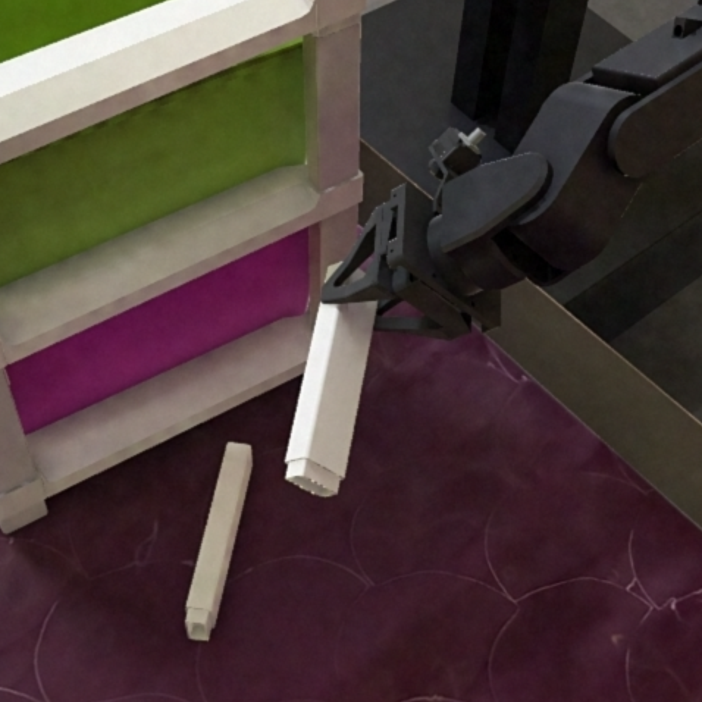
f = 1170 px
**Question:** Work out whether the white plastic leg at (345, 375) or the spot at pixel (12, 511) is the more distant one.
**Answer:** The spot at pixel (12, 511).

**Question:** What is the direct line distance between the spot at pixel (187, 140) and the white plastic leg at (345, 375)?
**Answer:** My estimate is 21.2 cm.

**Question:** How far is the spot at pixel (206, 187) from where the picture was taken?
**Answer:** Depth: 91.4 cm.

